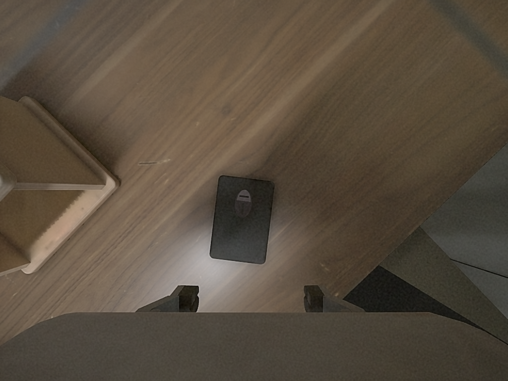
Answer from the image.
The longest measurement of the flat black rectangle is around 9.8 cm.
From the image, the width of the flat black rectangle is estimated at 6.7 cm.
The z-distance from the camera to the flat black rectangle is 23.1 cm.
